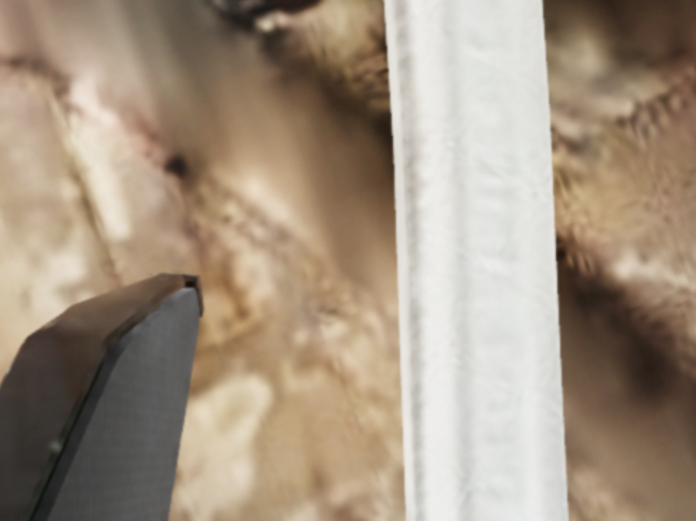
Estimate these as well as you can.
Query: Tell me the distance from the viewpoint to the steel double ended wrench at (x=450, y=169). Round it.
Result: 12 cm
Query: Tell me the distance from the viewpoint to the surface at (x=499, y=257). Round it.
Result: 12 cm
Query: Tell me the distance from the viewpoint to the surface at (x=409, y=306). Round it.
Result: 12 cm
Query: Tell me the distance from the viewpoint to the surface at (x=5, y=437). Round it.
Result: 7 cm
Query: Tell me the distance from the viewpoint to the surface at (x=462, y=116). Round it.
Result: 12 cm
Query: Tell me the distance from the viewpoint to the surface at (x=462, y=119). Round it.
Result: 12 cm
